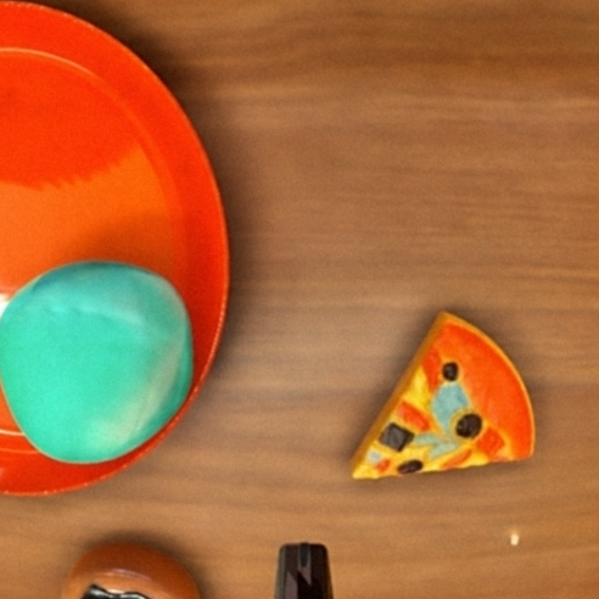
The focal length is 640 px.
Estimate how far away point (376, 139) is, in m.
0.22
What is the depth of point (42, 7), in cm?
18.5
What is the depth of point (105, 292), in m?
0.18
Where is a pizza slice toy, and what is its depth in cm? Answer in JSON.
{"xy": [463, 420], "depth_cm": 21.8}
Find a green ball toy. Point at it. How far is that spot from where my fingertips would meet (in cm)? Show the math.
Where the fingertips would meet: at (303, 573), depth ≈ 13.5 cm
Green ball toy: at (110, 329), depth ≈ 17.2 cm
Ahead = object depth - fingertip depth = 17.2 - 13.5 = 3.7 cm
Right of the fingertips ≈ -5.3 cm
Down from the fingertips ≈ -5.3 cm
Straight-line distance = √(ahead² + right² + down²) = √(3.7² + (-5.3)² + (-5.3)²) = 8.4 cm
